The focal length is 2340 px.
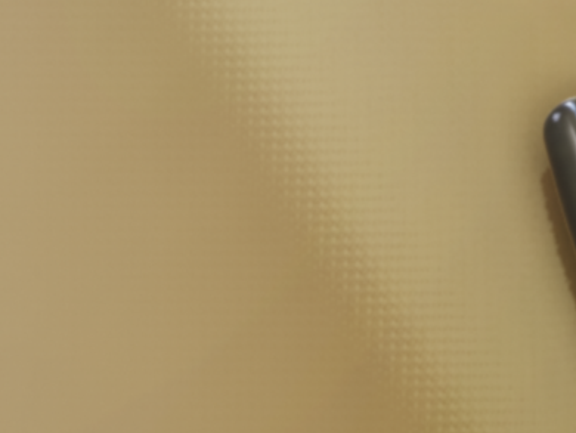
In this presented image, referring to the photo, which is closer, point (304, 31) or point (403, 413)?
point (403, 413)

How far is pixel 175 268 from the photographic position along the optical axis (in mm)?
387

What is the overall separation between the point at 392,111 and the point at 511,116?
20 mm

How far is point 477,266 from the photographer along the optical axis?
1.255 ft

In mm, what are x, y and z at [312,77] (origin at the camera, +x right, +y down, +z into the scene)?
(4, -24, 399)

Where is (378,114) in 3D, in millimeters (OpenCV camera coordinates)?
(15, -17, 395)

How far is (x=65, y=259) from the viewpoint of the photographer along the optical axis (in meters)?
0.390

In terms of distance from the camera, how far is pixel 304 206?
1.278ft

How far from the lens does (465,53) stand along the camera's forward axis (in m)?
0.398

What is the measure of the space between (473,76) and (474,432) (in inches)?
2.46

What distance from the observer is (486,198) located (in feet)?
1.270

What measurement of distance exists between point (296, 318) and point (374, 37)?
0.172ft

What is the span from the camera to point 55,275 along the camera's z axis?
1.276ft

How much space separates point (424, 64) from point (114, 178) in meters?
0.056

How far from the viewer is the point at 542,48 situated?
0.397m

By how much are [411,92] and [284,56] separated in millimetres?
23

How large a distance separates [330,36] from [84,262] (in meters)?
0.057

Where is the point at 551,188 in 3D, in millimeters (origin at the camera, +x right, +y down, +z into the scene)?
(43, -5, 387)

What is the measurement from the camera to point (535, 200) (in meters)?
0.386
